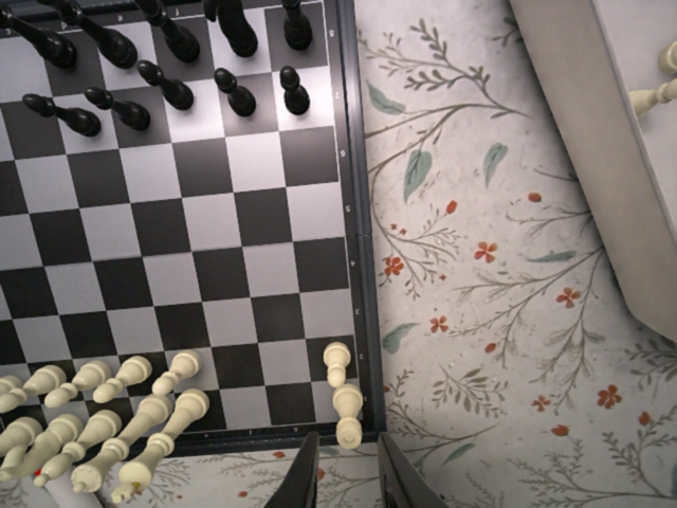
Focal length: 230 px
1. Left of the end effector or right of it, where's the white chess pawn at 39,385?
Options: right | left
left
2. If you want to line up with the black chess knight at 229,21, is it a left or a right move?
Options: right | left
left
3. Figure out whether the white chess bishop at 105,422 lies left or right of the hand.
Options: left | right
left
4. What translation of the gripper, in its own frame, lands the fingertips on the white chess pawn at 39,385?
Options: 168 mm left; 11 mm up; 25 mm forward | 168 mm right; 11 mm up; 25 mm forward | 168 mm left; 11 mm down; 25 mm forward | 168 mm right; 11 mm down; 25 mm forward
168 mm left; 11 mm up; 25 mm forward
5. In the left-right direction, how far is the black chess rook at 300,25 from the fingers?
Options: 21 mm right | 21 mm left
21 mm left
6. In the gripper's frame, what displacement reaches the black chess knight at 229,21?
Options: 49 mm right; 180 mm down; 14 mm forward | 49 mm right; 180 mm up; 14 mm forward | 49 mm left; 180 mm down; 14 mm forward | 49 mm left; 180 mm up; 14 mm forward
49 mm left; 180 mm up; 14 mm forward
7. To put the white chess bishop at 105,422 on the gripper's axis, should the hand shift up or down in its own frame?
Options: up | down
down
